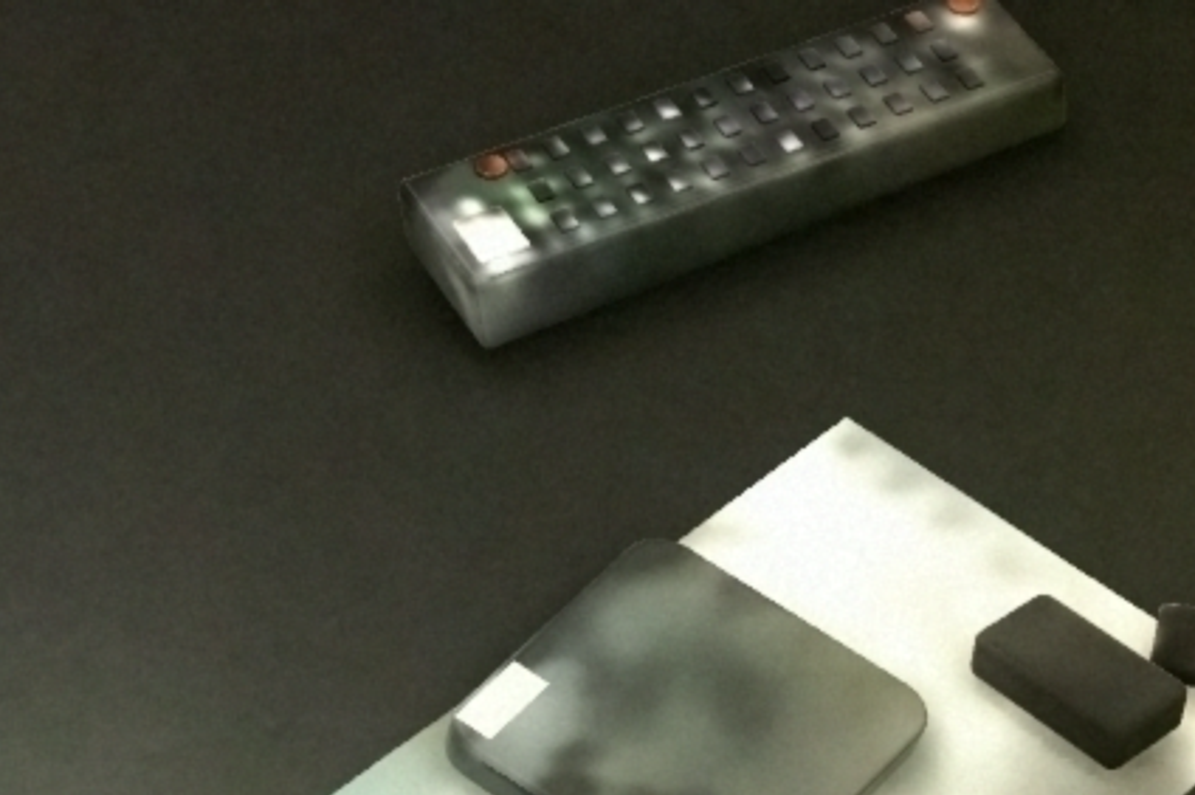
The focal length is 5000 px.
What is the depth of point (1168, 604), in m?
1.125
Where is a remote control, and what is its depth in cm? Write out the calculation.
Location: (948, 85)
Opposite edges: (429, 270), (1045, 56)
Apparent size = sqrt((1045 - 429)^2 + (270 - 56)^2) = 652 px
Real size ≈ 16.7 cm
Depth = focal length * real size / apparent size = 5000 * 16.7 / 652 = 128.1 cm
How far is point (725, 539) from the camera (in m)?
1.151
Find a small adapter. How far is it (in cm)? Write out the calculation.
Location: (1120, 709)
Opposite edges: (990, 623), (1163, 738)
Apparent size = sqrt((1163 - 990)^2 + (738 - 623)^2) = 208 px
Real size ≈ 4.6 cm
Depth = focal length * real size / apparent size = 5000 * 4.6 / 208 = 110.6 cm
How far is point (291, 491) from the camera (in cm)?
117.1
